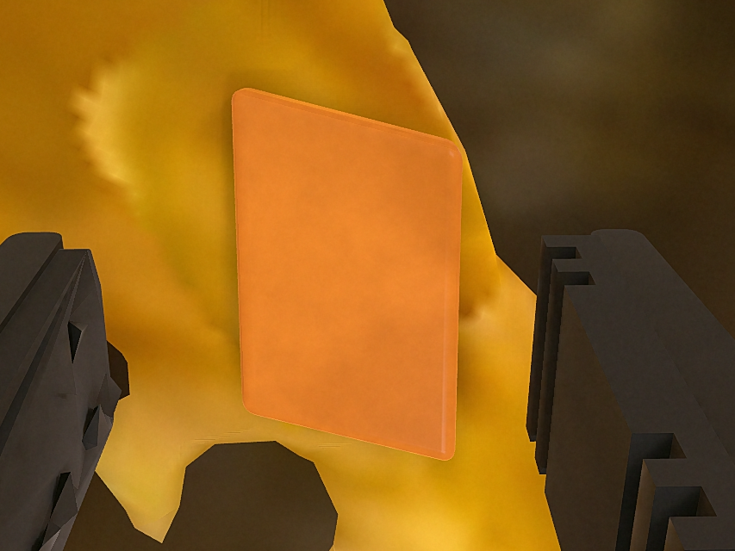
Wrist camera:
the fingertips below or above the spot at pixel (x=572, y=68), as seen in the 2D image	below
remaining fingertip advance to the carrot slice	0.01 m
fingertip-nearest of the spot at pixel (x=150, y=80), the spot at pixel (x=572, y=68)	the spot at pixel (x=150, y=80)
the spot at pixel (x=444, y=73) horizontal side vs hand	right
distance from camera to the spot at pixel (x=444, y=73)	0.11 m
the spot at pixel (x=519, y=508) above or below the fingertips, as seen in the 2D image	below
